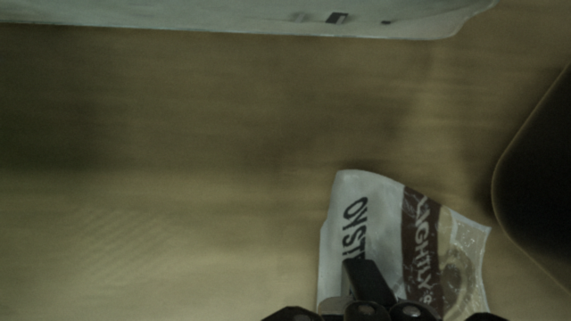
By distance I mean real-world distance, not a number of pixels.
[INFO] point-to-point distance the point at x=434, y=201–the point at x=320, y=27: 7 cm
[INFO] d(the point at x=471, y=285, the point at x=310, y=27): 11 cm
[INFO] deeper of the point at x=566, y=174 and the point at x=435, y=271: the point at x=435, y=271
